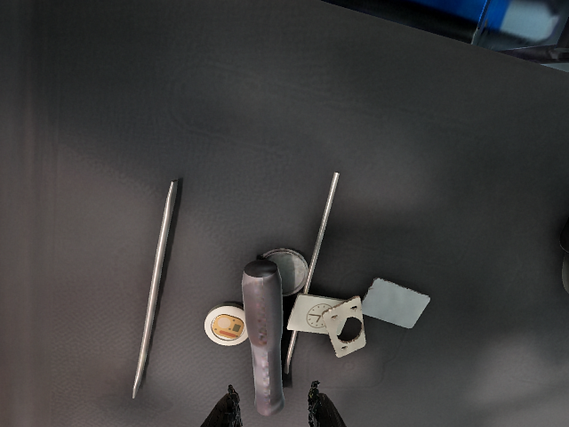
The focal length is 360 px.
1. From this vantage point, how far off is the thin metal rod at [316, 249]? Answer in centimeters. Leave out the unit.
15.5
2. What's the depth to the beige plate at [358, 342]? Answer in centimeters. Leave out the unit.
17.4
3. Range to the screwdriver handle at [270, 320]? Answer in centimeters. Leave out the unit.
14.8
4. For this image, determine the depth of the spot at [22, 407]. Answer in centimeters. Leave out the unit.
17.8
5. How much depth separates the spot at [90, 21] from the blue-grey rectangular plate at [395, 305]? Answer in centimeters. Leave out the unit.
4.3
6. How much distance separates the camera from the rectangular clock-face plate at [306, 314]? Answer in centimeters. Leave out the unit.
16.3
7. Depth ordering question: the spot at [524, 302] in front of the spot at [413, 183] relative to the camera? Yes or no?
no
